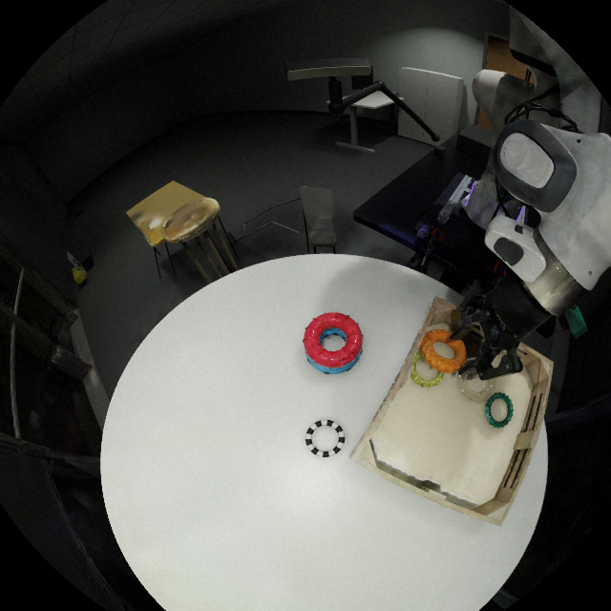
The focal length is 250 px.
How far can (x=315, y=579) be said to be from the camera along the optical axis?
0.731ft

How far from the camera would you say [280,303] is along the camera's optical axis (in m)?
0.496

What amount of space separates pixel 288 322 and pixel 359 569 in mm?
464

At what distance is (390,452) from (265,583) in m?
0.316

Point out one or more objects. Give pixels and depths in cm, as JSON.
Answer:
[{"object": "orange ring", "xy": [429, 343], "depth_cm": 37.6}, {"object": "striped ring", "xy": [330, 422], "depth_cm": 35.9}, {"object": "chair", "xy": [325, 236], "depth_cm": 114.4}, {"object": "clear ring", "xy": [459, 383], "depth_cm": 34.6}, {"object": "wooden box", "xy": [413, 445], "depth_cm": 32.5}, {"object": "red ring", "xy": [311, 345], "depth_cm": 38.2}]

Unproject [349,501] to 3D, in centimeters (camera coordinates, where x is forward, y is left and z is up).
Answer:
(29.5, -6.7, -29.8)

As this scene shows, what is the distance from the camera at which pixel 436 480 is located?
28.7 centimetres

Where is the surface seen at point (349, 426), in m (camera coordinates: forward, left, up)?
(0.360, -0.070, -0.190)

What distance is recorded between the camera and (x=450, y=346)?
38.9 centimetres

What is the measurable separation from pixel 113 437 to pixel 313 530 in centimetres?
44.0

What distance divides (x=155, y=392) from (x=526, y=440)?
69.0 centimetres

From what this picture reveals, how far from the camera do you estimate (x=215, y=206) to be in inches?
50.78

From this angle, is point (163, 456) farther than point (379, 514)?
Yes

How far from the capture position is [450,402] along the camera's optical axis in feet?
1.147

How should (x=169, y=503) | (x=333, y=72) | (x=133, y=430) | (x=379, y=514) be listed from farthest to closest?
(x=133, y=430) → (x=333, y=72) → (x=169, y=503) → (x=379, y=514)

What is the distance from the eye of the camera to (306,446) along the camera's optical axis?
0.351 m

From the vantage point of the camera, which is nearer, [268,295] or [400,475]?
[400,475]

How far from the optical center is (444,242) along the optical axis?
0.549 metres
